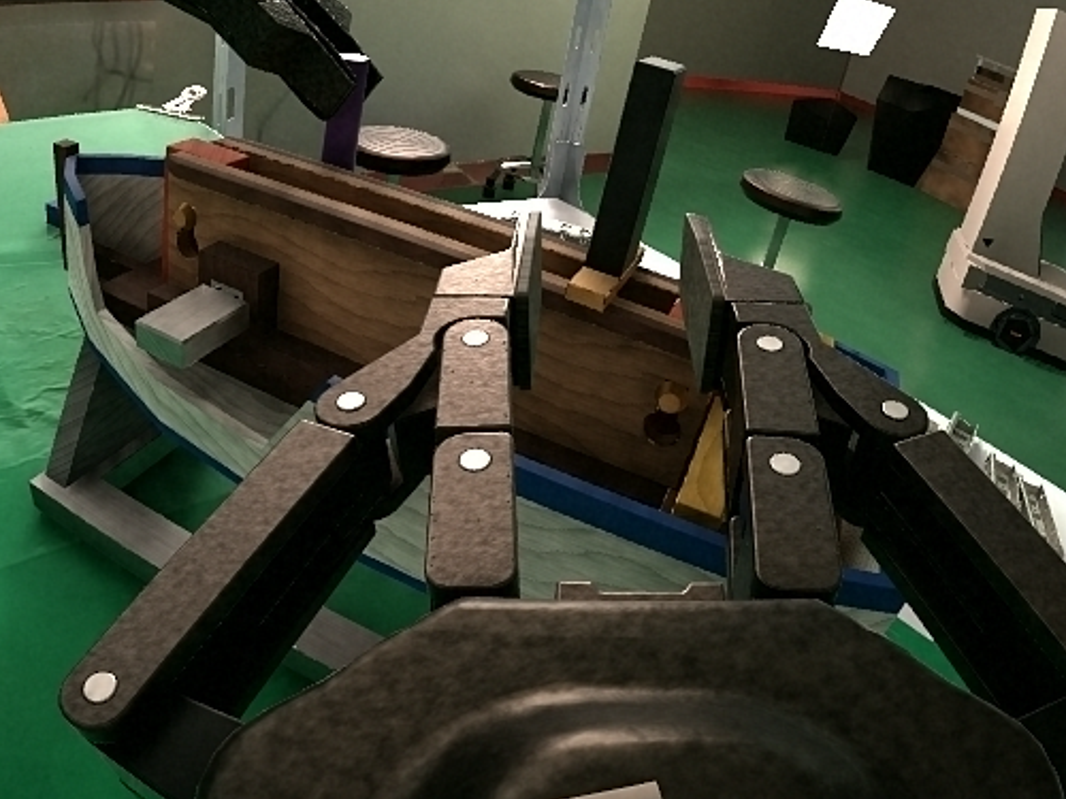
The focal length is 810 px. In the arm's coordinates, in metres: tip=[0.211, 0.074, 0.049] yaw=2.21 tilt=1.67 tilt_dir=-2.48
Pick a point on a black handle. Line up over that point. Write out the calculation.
Black handle: pixel (627, 173)
Where the gripper would land: (532, 535)
Gap right in the image ≈ 0.003 m
Gap up in the image ≈ 0.025 m
Image right, in the arm's axes = (cos(yaw), sin(yaw)) = (cos(2.21), sin(2.21)) = (-0.597, 0.803)
Image up, in the arm's axes = (-sin(yaw), cos(yaw)) = (-0.803, -0.597)
Move = gap right × image right + gap up × image up = 0.003 × (-0.597, 0.803) + 0.025 × (-0.803, -0.597) = (-0.022, -0.013) m
New position = tip + move = (0.211, 0.074) + (-0.022, -0.013) = (0.189, 0.061) m
Length of the move = √((-0.022)² + (-0.013)²) = 0.026 m
Already lined up (within 0.02 m)? 0.026 ≥ 0.02, so no
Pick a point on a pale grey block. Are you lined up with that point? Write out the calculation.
Pale grey block: pixel (173, 329)
Where the gripper would land: (532, 535)
Gap right in the image ≈ -0.106 m
Gap up in the image ≈ 0.017 m
Image right, in the arm's axes = (cos(yaw), sin(yaw)) = (cos(2.21), sin(2.21)) = (-0.597, 0.803)
Image up, in the arm's axes = (-sin(yaw), cos(yaw)) = (-0.803, -0.597)
Move = gap right × image right + gap up × image up = -0.106 × (-0.597, 0.803) + 0.017 × (-0.803, -0.597) = (0.050, -0.095) m
New position = tip + move = (0.211, 0.074) + (0.050, -0.095) = (0.261, -0.021) m
Length of the move = √(0.050² + (-0.095)²) = 0.107 m
Lined up (within 0.02 m)? 0.107 ≥ 0.02, so no
